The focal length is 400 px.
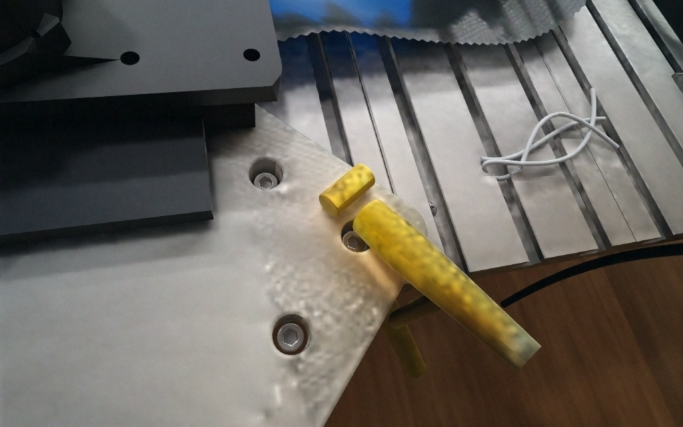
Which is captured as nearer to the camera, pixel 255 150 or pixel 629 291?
pixel 255 150

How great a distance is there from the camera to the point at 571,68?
258 mm

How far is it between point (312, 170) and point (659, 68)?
252mm

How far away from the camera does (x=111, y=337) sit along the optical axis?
125mm

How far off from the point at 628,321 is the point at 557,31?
3.417 feet

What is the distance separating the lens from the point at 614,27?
0.883 ft

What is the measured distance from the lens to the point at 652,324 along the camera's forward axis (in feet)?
3.374

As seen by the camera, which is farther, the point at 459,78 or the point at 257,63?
the point at 459,78

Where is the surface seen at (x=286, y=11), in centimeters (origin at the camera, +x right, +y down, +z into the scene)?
(-2.6, -9.7, 19.1)

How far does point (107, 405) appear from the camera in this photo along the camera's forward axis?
11.7 centimetres

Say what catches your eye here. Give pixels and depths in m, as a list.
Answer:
- yellow tapered cylinder (471, 305): 0.122 m
- loose light grey cords (556, 114): 0.212 m

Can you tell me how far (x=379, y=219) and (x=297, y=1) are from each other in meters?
0.129

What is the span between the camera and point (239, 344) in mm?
131

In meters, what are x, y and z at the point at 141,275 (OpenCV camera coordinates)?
(-0.067, 0.021, 0.134)

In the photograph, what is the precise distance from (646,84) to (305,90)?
0.217 meters

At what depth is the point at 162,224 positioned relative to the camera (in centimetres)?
13.8

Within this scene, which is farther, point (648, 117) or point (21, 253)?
point (648, 117)

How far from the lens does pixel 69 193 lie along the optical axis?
0.130 meters
